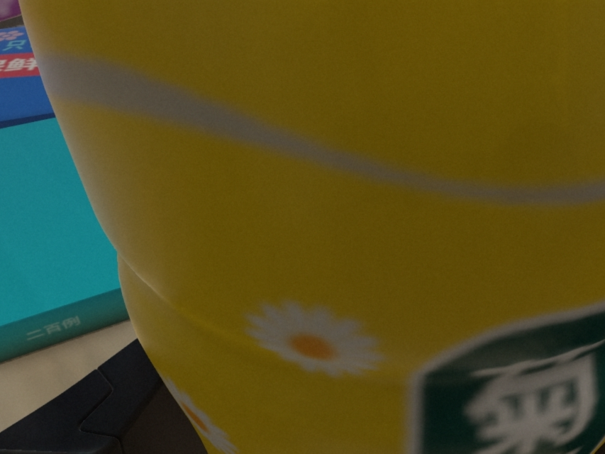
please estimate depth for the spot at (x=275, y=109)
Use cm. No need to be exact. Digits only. 3
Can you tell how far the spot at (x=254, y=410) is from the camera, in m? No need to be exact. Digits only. 0.05
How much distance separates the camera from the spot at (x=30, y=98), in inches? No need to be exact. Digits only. 16
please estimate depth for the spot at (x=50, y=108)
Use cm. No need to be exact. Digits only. 40
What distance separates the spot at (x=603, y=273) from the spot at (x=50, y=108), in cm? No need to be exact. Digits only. 42
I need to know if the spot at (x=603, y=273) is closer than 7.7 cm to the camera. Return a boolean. true
